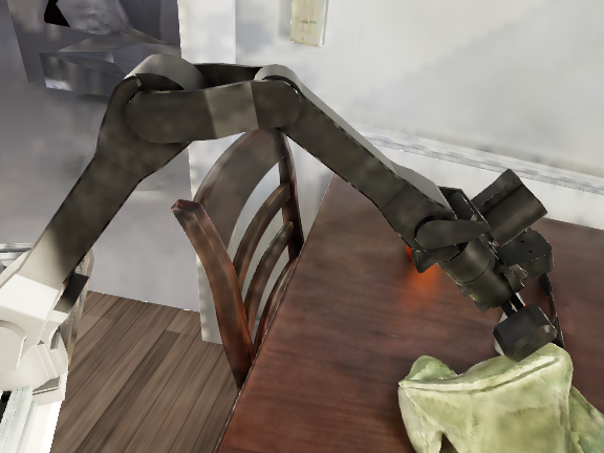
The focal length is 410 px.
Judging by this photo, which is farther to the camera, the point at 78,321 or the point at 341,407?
the point at 78,321

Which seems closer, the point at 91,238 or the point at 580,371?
the point at 91,238

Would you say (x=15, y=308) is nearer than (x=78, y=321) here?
Yes

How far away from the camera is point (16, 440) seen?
17.61 inches

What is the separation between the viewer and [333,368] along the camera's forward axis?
57.5 cm

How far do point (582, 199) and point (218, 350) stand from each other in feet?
4.204

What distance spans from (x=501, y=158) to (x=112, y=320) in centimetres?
144.0

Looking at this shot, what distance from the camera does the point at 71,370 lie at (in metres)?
1.464

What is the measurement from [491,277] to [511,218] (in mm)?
80

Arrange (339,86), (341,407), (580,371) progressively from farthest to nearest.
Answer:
(339,86) → (580,371) → (341,407)

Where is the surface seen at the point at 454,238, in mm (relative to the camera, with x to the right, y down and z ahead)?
(155, 13, 392)

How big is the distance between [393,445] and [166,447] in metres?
0.976

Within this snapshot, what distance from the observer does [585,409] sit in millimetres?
467

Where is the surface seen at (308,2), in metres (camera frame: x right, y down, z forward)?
(0.027, -0.463, 0.904)

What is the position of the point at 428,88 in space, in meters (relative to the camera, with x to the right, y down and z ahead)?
(0.306, -0.325, 0.955)

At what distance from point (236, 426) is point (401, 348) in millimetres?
255

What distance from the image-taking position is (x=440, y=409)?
45.3cm

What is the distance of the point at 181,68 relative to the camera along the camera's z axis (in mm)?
348

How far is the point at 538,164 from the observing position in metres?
0.962

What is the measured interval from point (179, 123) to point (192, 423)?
3.984ft

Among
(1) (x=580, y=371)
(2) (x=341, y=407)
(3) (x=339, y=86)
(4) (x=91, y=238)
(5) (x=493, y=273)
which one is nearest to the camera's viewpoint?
(4) (x=91, y=238)

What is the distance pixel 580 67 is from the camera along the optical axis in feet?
2.747

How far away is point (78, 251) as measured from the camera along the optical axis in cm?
40.8
